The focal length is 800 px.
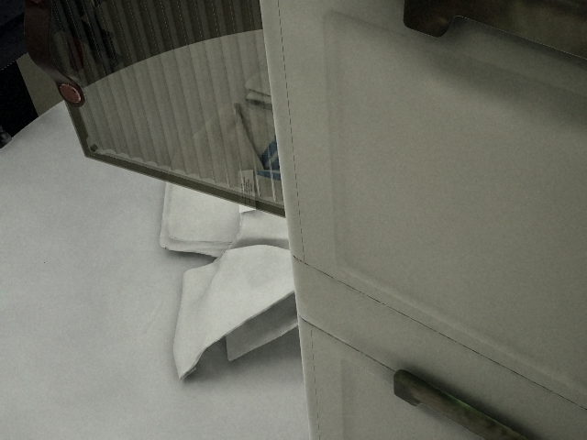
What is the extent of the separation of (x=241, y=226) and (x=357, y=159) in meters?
0.510

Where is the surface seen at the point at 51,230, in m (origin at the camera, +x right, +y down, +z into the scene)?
(-0.288, 0.013, 0.960)

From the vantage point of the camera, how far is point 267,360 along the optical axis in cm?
81.8

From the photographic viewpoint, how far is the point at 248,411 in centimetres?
78.1

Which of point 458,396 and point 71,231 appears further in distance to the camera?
point 71,231

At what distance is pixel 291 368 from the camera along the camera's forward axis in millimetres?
810

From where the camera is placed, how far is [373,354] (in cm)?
49.6

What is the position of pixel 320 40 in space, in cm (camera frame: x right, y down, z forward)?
(1.2, -7.6, 34.3)

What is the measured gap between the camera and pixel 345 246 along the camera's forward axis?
1.446 ft

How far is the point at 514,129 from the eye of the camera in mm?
313

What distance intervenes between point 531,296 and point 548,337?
27 mm

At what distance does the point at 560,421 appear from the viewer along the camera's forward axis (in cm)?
41.9

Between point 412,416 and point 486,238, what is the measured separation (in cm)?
20.0

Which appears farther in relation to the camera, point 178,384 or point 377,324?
point 178,384

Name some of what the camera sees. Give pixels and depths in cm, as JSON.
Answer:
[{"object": "white towel", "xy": [247, 284], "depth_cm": 80.2}]

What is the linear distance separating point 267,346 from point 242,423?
8.8 centimetres

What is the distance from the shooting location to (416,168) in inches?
14.27

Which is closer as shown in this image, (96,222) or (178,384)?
(178,384)
